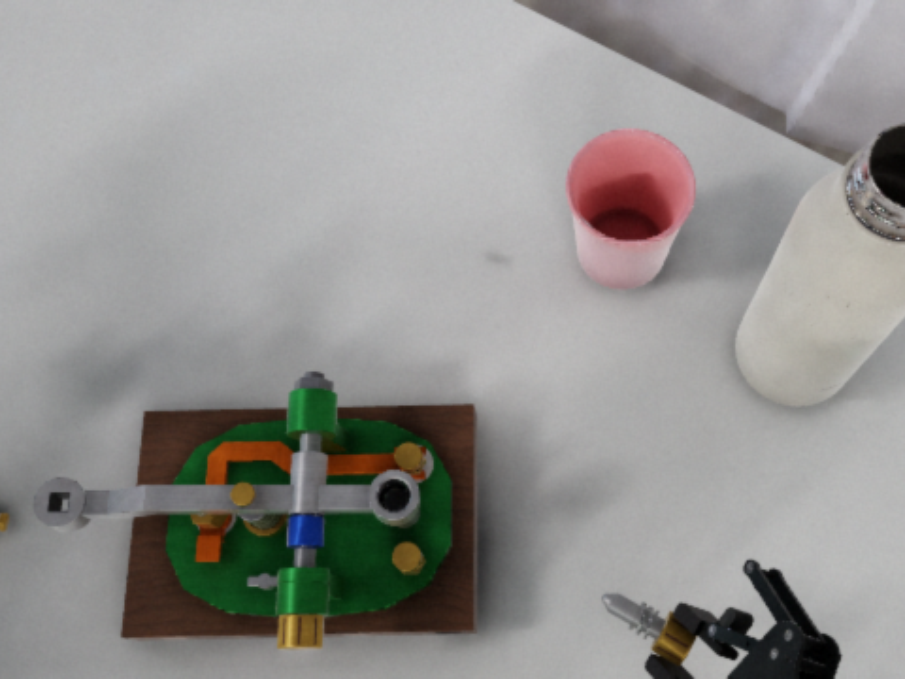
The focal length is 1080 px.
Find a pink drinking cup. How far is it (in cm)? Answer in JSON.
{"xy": [626, 223], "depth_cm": 64.2}
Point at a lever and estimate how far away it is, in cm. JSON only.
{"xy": [349, 498], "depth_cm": 51.6}
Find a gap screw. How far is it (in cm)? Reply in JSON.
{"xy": [677, 634], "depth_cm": 49.4}
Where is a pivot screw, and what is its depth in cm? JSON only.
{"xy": [308, 632], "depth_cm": 49.1}
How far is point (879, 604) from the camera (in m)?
0.57
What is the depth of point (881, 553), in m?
0.58
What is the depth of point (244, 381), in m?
0.61
